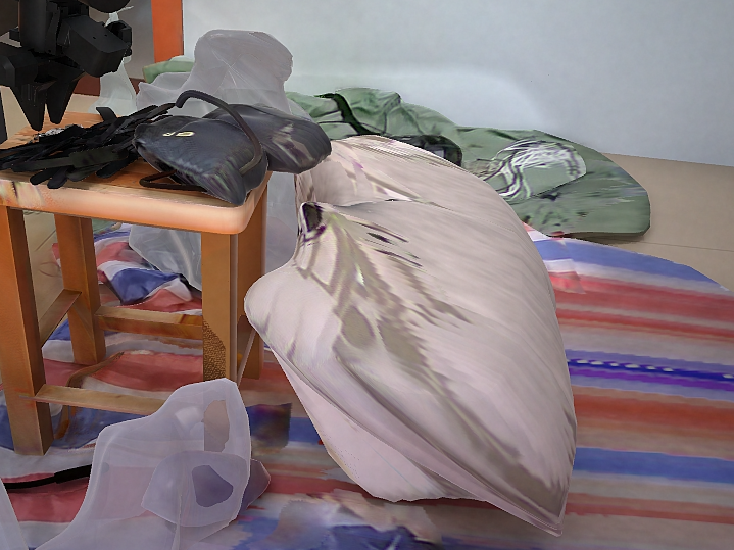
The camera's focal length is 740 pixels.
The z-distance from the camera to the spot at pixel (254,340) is 108.1 centimeters.
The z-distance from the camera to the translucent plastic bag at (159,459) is 76.9 centimeters.
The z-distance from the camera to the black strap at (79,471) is 92.7 centimeters.
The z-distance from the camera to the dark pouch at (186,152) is 77.5 centimeters.
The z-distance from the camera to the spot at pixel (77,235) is 101.6 centimeters.
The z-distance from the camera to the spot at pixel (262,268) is 102.7 centimeters.
